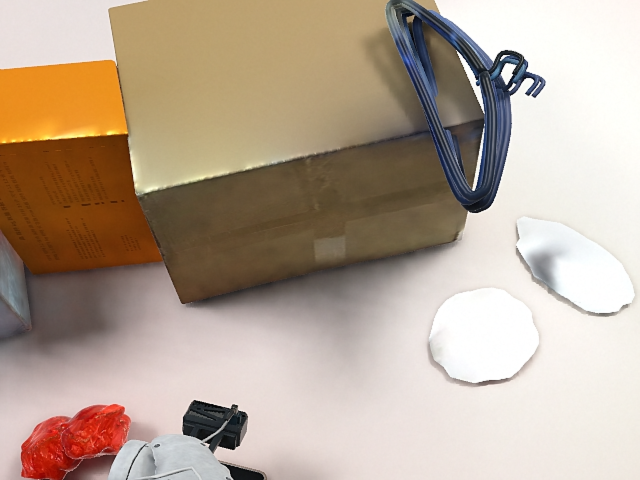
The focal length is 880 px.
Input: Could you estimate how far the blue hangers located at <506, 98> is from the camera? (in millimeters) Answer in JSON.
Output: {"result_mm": 1015}
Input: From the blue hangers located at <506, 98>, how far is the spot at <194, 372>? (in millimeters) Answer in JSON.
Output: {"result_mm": 527}
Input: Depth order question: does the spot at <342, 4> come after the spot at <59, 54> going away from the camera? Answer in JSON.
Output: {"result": false}
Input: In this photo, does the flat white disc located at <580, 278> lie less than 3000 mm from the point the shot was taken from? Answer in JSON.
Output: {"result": true}
